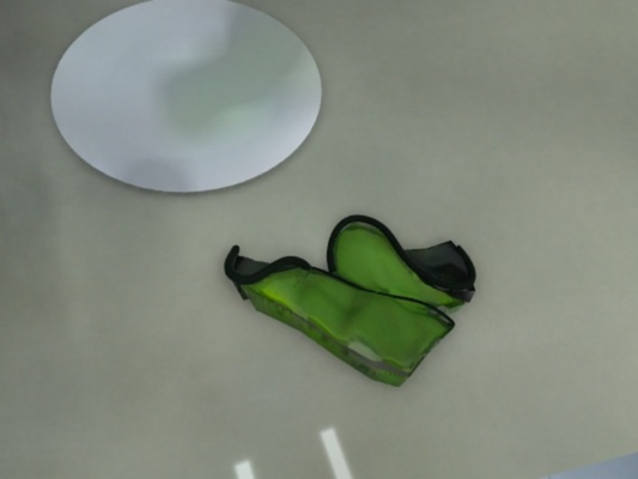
the white oval plate at 201,72 z-depth ... 50 cm
point 220,48 z-depth ... 52 cm
point 279,72 z-depth ... 51 cm
point 285,47 z-depth ... 53 cm
point 315,278 z-depth ... 40 cm
point 439,279 z-depth ... 40 cm
point 455,293 z distance from camera ... 41 cm
